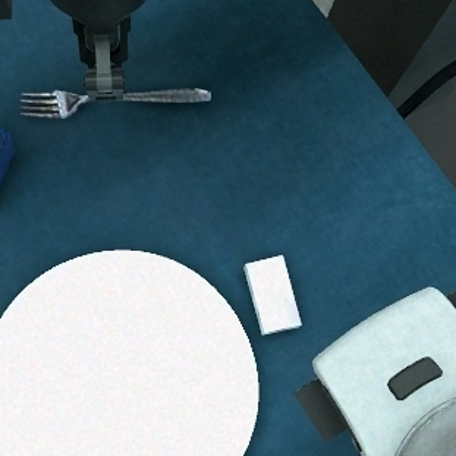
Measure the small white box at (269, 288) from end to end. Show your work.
Actual size ≈ 5.8 cm
Edges: (262, 259), (281, 331)
Apparent size = √((281 − 262)² + (331 − 259)²) = 74 px
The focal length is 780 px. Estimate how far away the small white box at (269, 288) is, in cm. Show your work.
Distance = focal length × actual size ÷ apparent size = 780 × 5.8 ÷ 74 = 61.1 cm
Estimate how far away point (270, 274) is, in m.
0.616
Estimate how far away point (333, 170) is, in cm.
65.6
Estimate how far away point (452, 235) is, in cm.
64.0
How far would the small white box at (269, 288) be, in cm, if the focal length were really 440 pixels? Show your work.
Distance = focal length × actual size ÷ apparent size = 440 × 5.8 ÷ 74 = 34.5 cm
